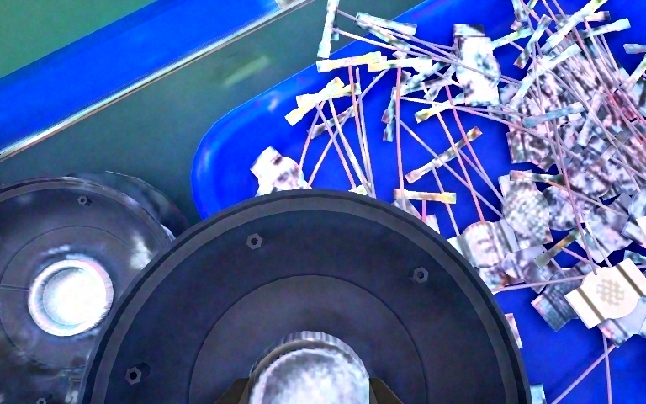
Could you tell me how far apart the pale strip at column 590, row 119 and pixel column 329, row 114 really are?
Answer: approx. 14.0 cm
Could you tell me how far apart pixel column 585, row 309 and pixel column 166, row 71 really are?
Answer: approx. 26.1 cm
Could you tell me how far apart pixel column 230, row 395 and pixel column 625, row 259 really are?
Answer: approx. 21.3 cm
Could you tell me how far apart pixel column 487, row 384 and pixel column 576, row 80 really are?
Answer: approx. 19.9 cm
Say the depth of pixel column 576, row 80.
Answer: approx. 23.6 cm
What depth would a depth sensor at the camera report for pixel column 625, row 259?
Answer: approx. 21.6 cm
Which one is less deep in the scene, pixel column 329, row 114 or pixel column 487, row 384?
Answer: pixel column 487, row 384
How much extra distance from the camera does pixel column 166, row 71 have compared with pixel column 230, row 395?
Answer: approx. 15.6 cm
